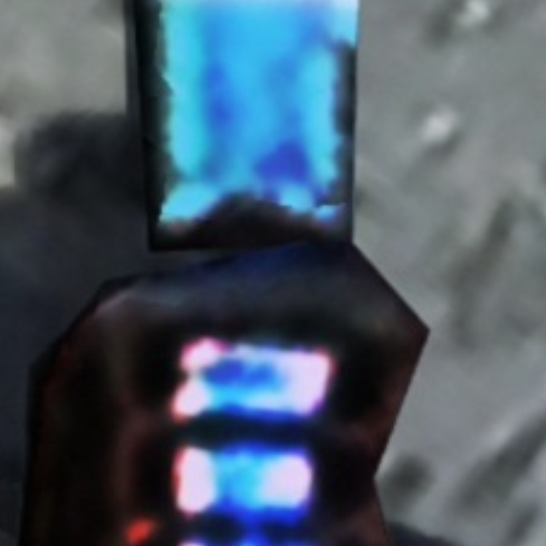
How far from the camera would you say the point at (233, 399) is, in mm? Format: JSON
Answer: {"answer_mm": 89}
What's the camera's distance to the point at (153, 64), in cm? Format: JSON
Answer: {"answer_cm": 8.7}
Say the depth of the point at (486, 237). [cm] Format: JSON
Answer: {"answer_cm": 15.7}
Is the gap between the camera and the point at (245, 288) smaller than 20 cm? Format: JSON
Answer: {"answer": true}
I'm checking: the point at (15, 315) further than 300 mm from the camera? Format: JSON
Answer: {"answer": false}
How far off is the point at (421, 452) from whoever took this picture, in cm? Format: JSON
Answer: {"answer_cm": 15.3}
